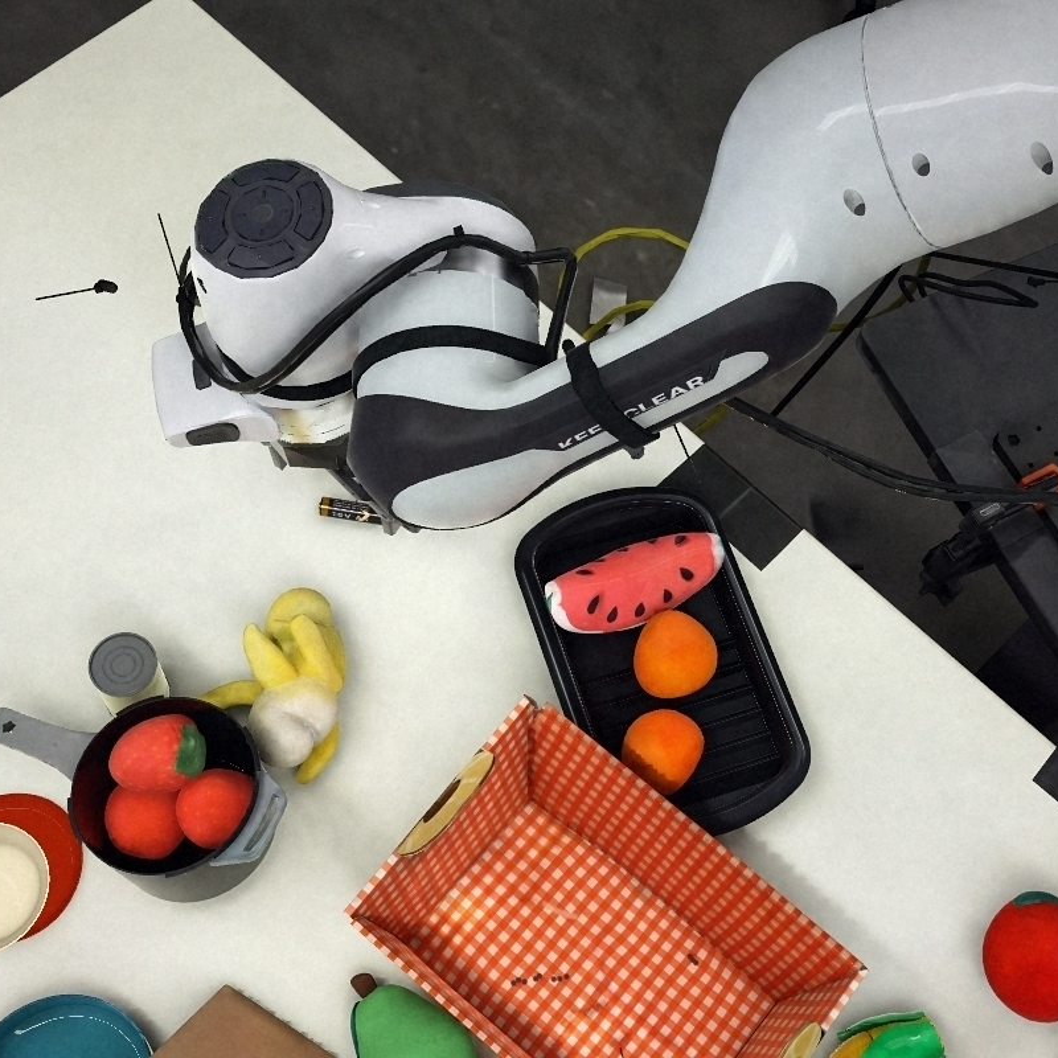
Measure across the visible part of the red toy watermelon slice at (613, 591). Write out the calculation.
Physical size ~ 13.1 cm
Endpoints: (550, 613), (724, 555)
Apparent size = sqrt((724 - 550)**2 + (613 - 555)**2) = 183 px
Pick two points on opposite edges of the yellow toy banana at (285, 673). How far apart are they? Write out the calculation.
Physical size ~ 7.7 cm
Endpoints: (242, 642), (338, 711)
Apparent size = sqrt((338 - 242)**2 + (711 - 642)**2) = 118 px
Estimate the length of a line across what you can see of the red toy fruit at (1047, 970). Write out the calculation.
Physical size ~ 8.2 cm
Endpoints: (1047, 893), (1047, 1023)
Apparent size = 1023 - 893 = 130 px
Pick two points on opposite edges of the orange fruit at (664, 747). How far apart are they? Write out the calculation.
Physical size ~ 5.3 cm
Endpoints: (633, 722), (692, 770)
Apparent size = sqrt((692 - 633)**2 + (770 - 722)**2) = 76 px
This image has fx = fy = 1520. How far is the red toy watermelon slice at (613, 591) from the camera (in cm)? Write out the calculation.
Depth = focal length * physical size / apparent size = 1520 * 13.1 / 183 = 108.8 cm
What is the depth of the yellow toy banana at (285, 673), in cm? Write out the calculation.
Depth = focal length * physical size / apparent size = 1520 * 7.7 / 118 = 99.2 cm
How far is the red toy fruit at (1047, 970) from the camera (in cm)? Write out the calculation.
Depth = focal length * physical size / apparent size = 1520 * 8.2 / 130 = 95.9 cm
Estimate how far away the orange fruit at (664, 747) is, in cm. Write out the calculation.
Depth = focal length * physical size / apparent size = 1520 * 5.3 / 76 = 106.0 cm
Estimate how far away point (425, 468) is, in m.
0.740
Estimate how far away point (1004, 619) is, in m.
1.978
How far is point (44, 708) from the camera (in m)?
1.023
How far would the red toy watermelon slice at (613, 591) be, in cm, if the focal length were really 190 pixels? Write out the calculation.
Depth = focal length * physical size / apparent size = 190 * 13.1 / 183 = 13.6 cm
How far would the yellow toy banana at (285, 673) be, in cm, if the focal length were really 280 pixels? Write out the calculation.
Depth = focal length * physical size / apparent size = 280 * 7.7 / 118 = 18.3 cm
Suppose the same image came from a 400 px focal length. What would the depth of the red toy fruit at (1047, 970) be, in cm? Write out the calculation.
Depth = focal length * physical size / apparent size = 400 * 8.2 / 130 = 25.2 cm
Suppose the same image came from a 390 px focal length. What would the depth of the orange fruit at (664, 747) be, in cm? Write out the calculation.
Depth = focal length * physical size / apparent size = 390 * 5.3 / 76 = 27.2 cm
